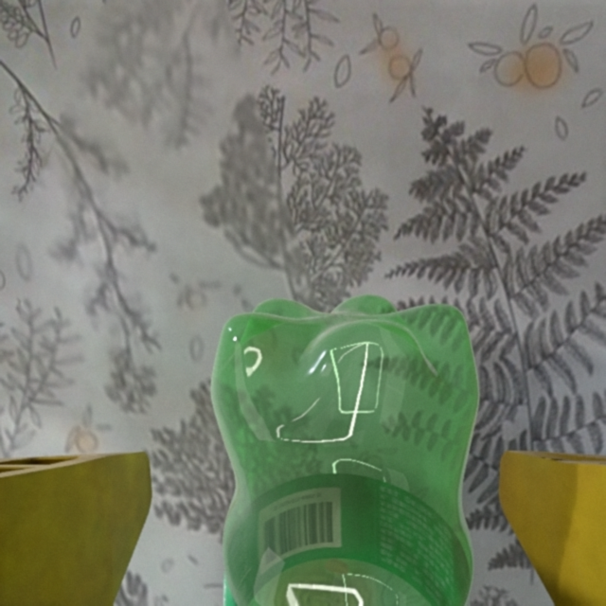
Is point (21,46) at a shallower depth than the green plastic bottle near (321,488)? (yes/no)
No
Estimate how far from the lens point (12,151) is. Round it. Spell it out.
Five inches
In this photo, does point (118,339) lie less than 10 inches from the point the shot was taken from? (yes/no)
Yes
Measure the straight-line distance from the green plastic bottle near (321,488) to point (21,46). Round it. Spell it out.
Six inches
